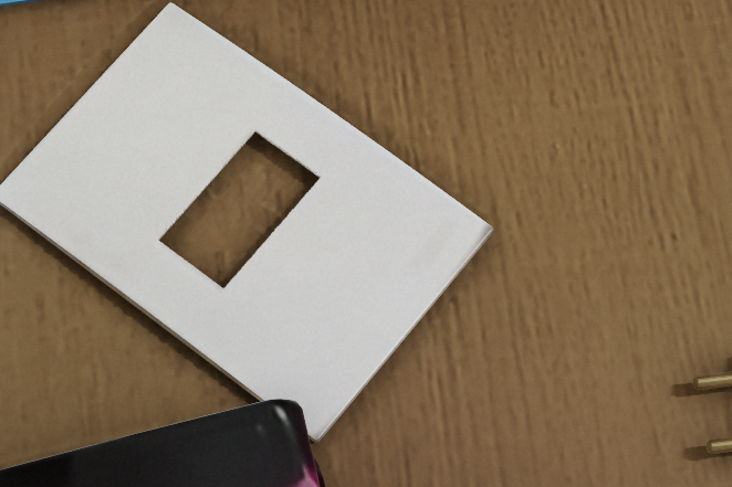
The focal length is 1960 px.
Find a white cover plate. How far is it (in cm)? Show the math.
Location: (184, 129)
Edge pixels: (85, 93), (406, 336)
Span in the image = sqrt((406 - 85)^2 + (336 - 93)^2) = 403 px
Actual span: about 12.5 cm
Distance from the camera = focal length * actual span / span in the image = 1960 * 12.5 / 403 = 60.8 cm
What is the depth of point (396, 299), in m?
0.571
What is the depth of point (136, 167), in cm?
58.8
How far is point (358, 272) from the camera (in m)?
0.573
